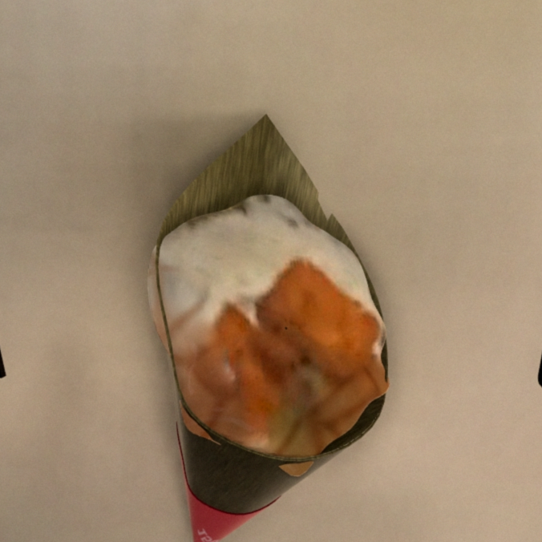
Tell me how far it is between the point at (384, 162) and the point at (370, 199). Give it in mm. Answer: 11 millimeters
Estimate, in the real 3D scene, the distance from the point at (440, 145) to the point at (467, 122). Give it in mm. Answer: 9 millimeters
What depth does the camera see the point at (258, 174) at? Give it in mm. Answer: 165 millimeters
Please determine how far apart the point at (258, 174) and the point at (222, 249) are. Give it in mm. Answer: 28 millimeters
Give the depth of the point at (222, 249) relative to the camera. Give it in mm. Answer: 149 millimeters
